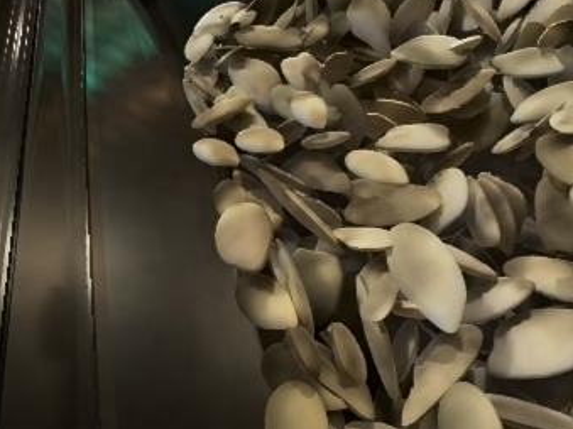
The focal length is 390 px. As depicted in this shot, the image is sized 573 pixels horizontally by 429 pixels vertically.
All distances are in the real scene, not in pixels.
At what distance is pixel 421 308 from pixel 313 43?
70 millimetres

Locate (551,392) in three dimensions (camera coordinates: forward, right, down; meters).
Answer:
(0.060, 0.043, 0.029)

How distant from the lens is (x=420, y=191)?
0.243ft

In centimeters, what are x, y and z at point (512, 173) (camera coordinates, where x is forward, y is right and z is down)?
(9.1, 5.7, -1.1)

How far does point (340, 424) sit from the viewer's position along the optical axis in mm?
54

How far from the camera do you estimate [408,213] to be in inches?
2.80

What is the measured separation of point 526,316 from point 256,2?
0.315 feet

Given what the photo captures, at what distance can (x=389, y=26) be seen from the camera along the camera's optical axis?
0.297ft

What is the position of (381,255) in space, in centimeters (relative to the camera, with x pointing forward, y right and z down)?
(7.0, 1.8, 0.7)

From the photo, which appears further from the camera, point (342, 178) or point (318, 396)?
point (342, 178)

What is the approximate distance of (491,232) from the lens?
67 mm

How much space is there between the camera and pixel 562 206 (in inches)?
2.70

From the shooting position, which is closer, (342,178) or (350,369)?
(350,369)

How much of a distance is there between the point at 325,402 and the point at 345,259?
29mm

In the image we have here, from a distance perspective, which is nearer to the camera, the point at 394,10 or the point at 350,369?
the point at 350,369

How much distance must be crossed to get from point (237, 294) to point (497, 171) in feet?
0.230

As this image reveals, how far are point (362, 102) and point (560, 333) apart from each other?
6.2cm

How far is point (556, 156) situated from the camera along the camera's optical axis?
67mm

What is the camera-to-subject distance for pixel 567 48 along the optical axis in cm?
7.4

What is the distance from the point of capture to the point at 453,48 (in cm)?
8.1
